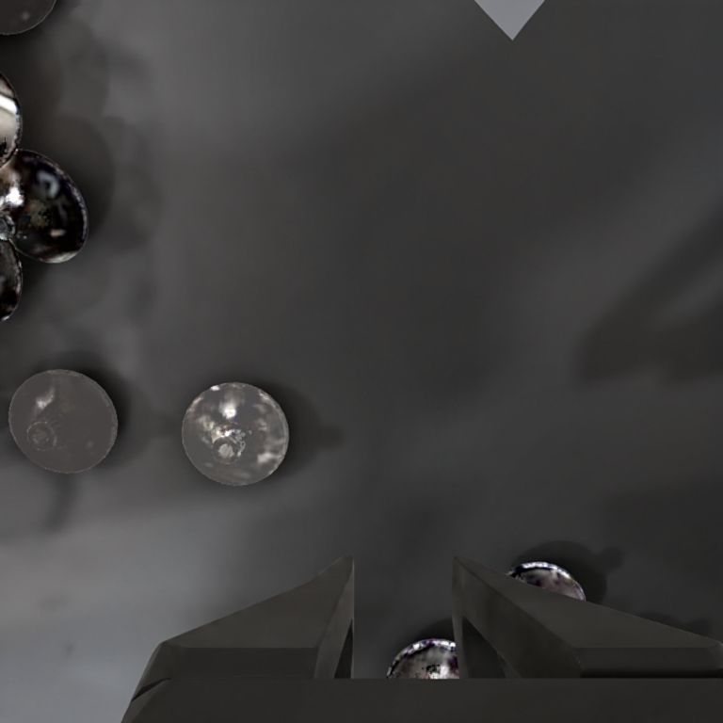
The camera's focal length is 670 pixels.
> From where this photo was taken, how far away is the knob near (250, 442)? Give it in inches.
Looks like 7.3 inches.
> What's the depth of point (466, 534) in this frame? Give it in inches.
About 8.0 inches.
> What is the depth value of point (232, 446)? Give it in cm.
The camera is 17.8 centimetres from point (232, 446).
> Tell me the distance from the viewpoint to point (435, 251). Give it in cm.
The depth is 18.6 centimetres.
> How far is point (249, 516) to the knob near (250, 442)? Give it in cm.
That's roughly 3.0 centimetres.
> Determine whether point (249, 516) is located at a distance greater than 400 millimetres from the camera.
no
